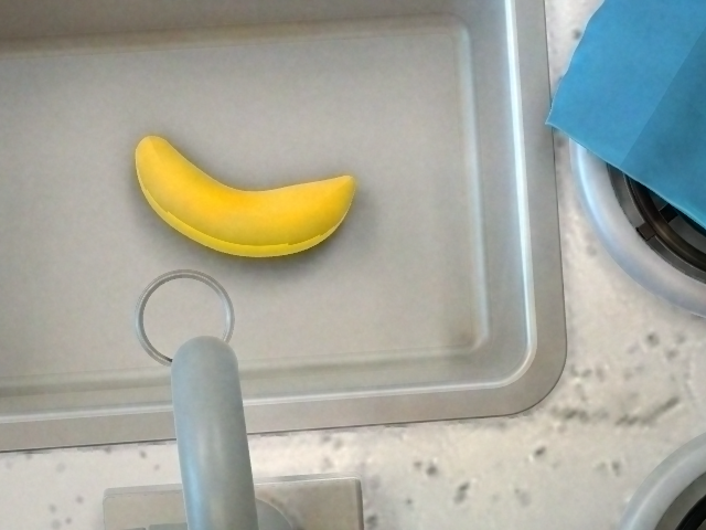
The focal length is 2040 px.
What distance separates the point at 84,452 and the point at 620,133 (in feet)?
0.731

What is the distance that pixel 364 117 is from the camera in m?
0.810

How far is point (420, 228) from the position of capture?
80.9 centimetres

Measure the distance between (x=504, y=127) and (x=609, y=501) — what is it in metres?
0.143

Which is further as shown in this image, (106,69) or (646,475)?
(106,69)

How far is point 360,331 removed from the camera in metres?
0.807

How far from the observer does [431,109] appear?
0.811 meters

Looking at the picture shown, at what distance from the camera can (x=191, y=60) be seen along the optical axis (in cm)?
80.7

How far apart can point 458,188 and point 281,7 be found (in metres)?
0.100

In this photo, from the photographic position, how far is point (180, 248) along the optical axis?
2.637 feet

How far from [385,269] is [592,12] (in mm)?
135

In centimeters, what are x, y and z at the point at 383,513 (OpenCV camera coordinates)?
(1.1, 9.0, 73.8)

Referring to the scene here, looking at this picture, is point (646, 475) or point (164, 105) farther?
point (164, 105)

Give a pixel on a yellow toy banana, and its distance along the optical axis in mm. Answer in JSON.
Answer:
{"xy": [220, 210], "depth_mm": 779}

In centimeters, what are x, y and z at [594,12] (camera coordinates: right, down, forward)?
(8.9, -9.3, 74.8)

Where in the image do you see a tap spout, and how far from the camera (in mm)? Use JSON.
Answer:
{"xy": [203, 359], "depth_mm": 564}

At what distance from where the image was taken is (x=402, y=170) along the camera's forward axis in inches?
31.88

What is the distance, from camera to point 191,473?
1.788ft
